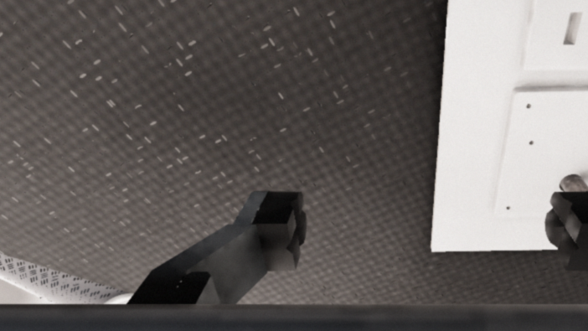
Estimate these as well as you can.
Give the depth of the surface at (202, 148) relative to the camera.
A. 30.0 centimetres
B. 15.1 centimetres
C. 59.6 centimetres
D. 118.3 centimetres
Answer: A. 30.0 centimetres
Let me check the distance from the surface at (202, 148) to the surface at (34, 54).
A. 11.7 centimetres
B. 21.9 centimetres
C. 41.0 centimetres
D. 76.8 centimetres
Answer: A. 11.7 centimetres
The surface at (322, 165) vs the surface at (95, 301): is the first one nearer the camera?
A. No
B. Yes
Answer: B. Yes
